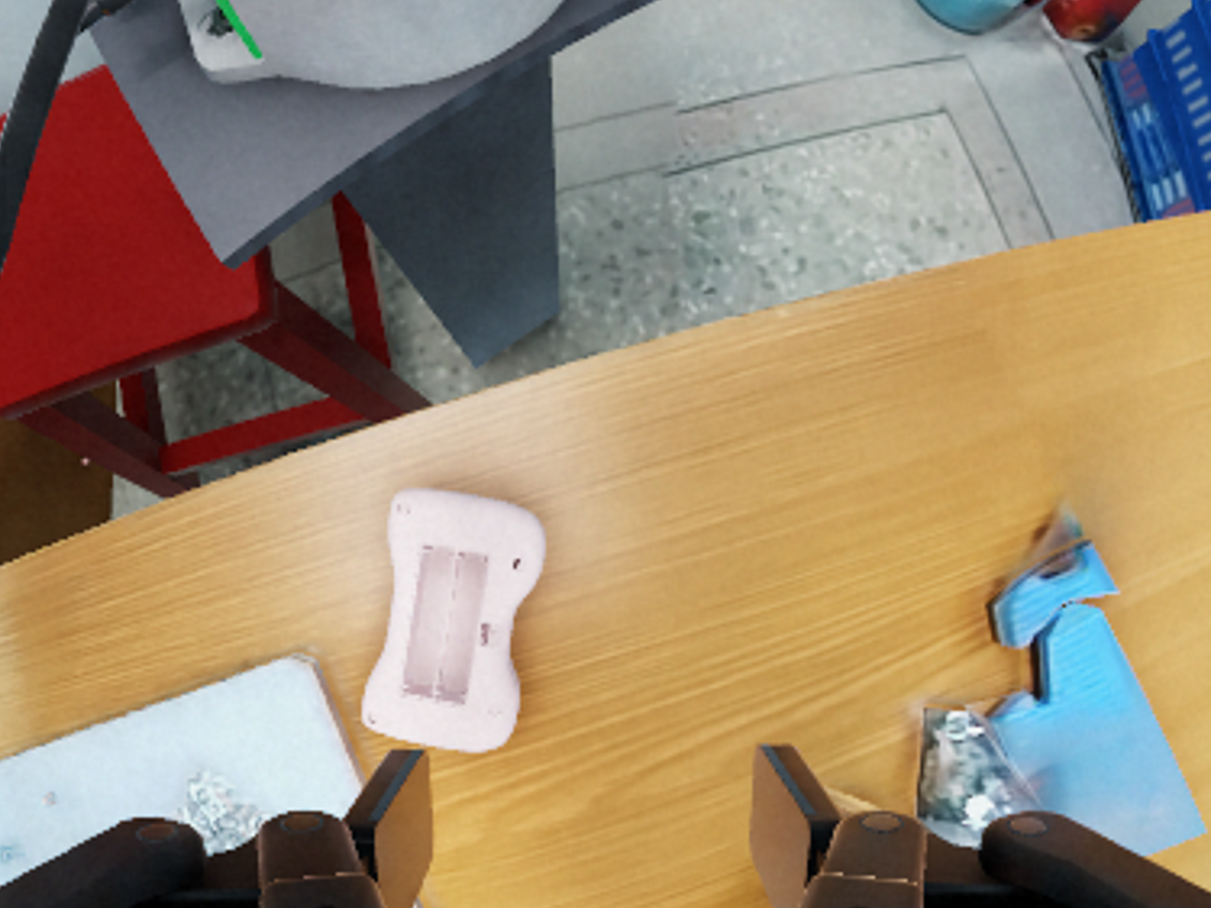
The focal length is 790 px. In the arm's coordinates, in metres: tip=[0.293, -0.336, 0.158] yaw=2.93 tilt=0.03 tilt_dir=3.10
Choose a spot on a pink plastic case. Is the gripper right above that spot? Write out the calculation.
Pink plastic case: at (463, 670)
Spot straight below the gripper: (579, 650)
Error right in the image ≈ -0.040 m
Error up in the image ≈ -0.006 m
Image right, in the arm's axes = (cos(yaw), sin(yaw)) = (cos(2.93), sin(2.93)) = (-0.978, 0.210)
Image up, in the arm's axes = (-sin(yaw), cos(yaw)) = (-0.210, -0.978)
Move = error right × image right + error up × image up = -0.040 × (-0.978, 0.210) + (-0.006) × (-0.210, -0.978) = (0.040, -0.003) m
New position = tip + move = (0.293, -0.336) + (0.040, -0.003) = (0.333, -0.339) m
Length of the move = √(0.040² + (-0.003)²) = 0.040 m
Lined up (within 0.02 m)? 0.040 ≥ 0.02, so no
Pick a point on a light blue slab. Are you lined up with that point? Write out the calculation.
Light blue slab: at (1064, 722)
Spot straight below the gripper: (579, 650)
Error right in the image ≈ 0.180 m
Error up in the image ≈ -0.029 m
Image right, in the arm's axes = (cos(yaw), sin(yaw)) = (cos(2.93), sin(2.93)) = (-0.978, 0.210)
Image up, in the arm's axes = (-sin(yaw), cos(yaw)) = (-0.210, -0.978)
Move = error right × image right + error up × image up = 0.180 × (-0.978, 0.210) + (-0.029) × (-0.210, -0.978) = (-0.170, 0.066) m
New position = tip + move = (0.293, -0.336) + (-0.170, 0.066) = (0.123, -0.270) m
Length of the move = √((-0.170)² + 0.066²) = 0.182 m
Lined up (within 0.02 m)? 0.182 ≥ 0.02, so no
